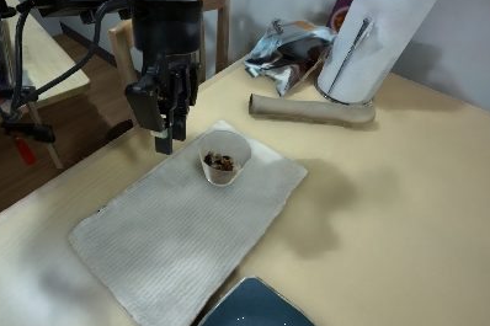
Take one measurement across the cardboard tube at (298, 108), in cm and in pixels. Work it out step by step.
Physical span ~ 28.4 cm
Opposite edges: (248, 103), (375, 116)
Span in pixels = sqrt((375 - 248)**2 + (116 - 103)**2) = 128 px
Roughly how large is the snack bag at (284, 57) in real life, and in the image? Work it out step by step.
Physical span ~ 17.0 cm
Opposite edges: (270, 77), (310, 22)
Span in pixels = sqrt((310 - 270)**2 + (77 - 22)**2) = 68 px
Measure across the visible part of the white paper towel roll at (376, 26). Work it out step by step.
Physical span ~ 14.0 cm
Opposite edges: (349, 9), (406, 46)
Span in pixels = sqrt((406 - 349)**2 + (46 - 9)**2) = 68 px
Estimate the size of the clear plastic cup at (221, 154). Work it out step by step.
Physical span ~ 9.0 cm
Opposite edges: (203, 136), (239, 173)
Span in pixels = sqrt((239 - 203)**2 + (173 - 136)**2) = 52 px
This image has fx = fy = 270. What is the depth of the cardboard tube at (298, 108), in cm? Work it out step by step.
Distance from the camera = focal length * physical span / span in pixels = 270 * 28.4 / 128 = 59.9 cm
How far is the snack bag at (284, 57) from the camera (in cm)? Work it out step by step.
Distance from the camera = focal length * physical span / span in pixels = 270 * 17.0 / 68 = 67.5 cm
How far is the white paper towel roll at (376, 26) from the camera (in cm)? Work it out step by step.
Distance from the camera = focal length * physical span / span in pixels = 270 * 14.0 / 68 = 55.6 cm
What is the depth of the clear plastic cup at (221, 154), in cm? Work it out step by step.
Distance from the camera = focal length * physical span / span in pixels = 270 * 9.0 / 52 = 46.7 cm
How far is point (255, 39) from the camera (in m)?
1.143
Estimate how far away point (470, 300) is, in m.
0.390
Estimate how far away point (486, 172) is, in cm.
56.4
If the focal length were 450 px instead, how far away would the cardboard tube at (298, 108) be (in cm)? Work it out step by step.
Distance from the camera = focal length * physical span / span in pixels = 450 * 28.4 / 128 = 99.8 cm
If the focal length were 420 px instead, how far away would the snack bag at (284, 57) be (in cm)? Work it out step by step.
Distance from the camera = focal length * physical span / span in pixels = 420 * 17.0 / 68 = 105.0 cm
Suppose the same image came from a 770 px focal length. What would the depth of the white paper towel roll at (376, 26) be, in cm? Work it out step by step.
Distance from the camera = focal length * physical span / span in pixels = 770 * 14.0 / 68 = 158.5 cm
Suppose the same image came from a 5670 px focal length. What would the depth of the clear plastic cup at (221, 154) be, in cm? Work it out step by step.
Distance from the camera = focal length * physical span / span in pixels = 5670 * 9.0 / 52 = 981.3 cm
